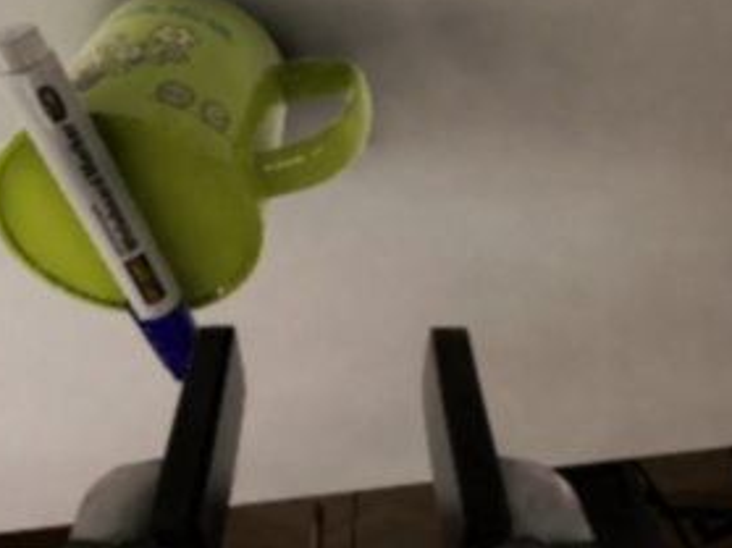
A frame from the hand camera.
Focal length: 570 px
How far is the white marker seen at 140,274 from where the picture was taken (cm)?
16.9cm from the camera.
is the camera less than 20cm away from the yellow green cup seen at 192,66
Yes.
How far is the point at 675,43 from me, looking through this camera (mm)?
Depth: 234mm.
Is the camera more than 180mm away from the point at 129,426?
Yes.
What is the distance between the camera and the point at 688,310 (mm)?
The camera is 366mm from the point at 688,310.
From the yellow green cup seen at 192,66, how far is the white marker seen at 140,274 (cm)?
Looks like 6.7cm.
